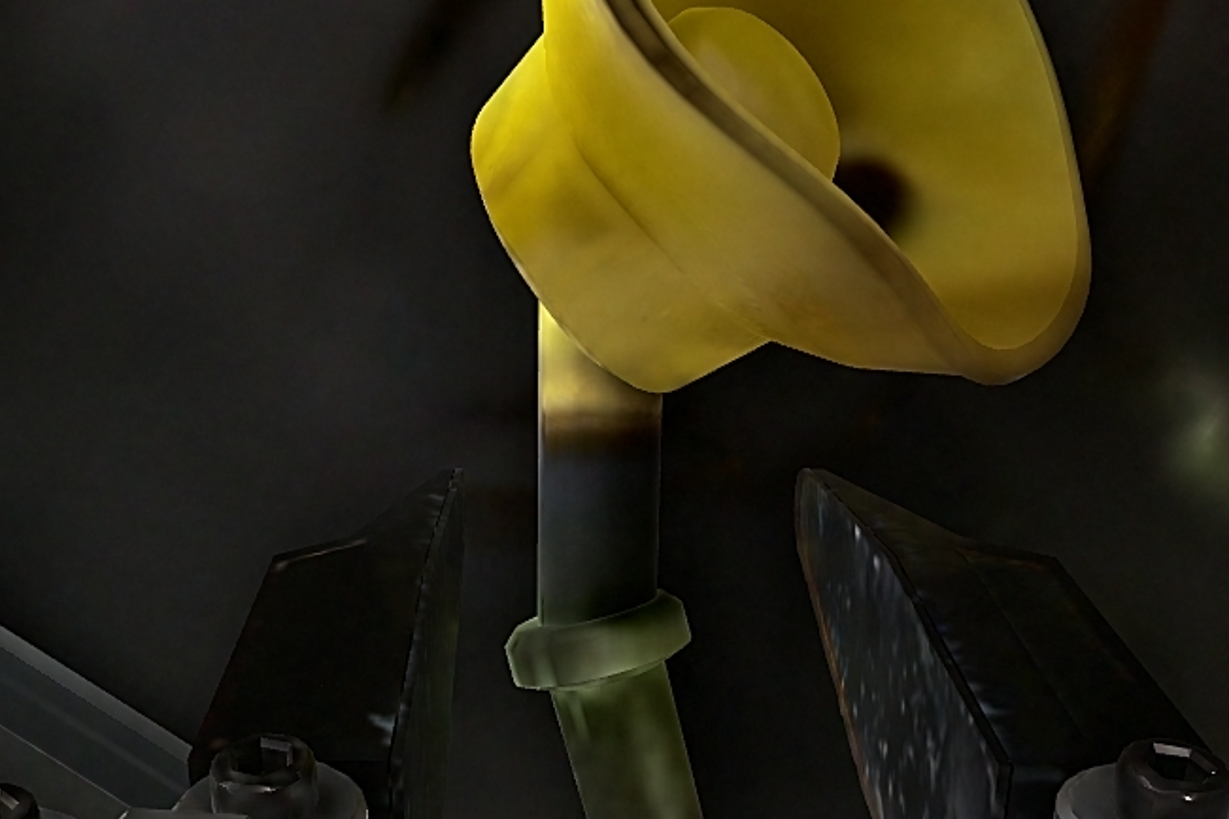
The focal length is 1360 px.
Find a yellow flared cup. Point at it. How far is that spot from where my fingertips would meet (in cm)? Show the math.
Where the fingertips would meet: pixel (629, 496), depth ≈ 13.3 cm
Yellow flared cup: pixel (716, 33), depth ≈ 12.1 cm
Forward = object depth - fingertip depth = 12.1 - 13.3 = -1.2 cm
Right of the fingertips ≈ 0.6 cm
Down from the fingertips ≈ -4.2 cm
Straight-line distance = sqrt(forward^2 + right^2 + down^2) = sqrt((-1.2)^2 + 0.6^2 + (-4.2)^2) = 4.4 cm
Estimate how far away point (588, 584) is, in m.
0.141
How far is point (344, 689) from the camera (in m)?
0.082
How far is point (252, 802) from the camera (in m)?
0.066
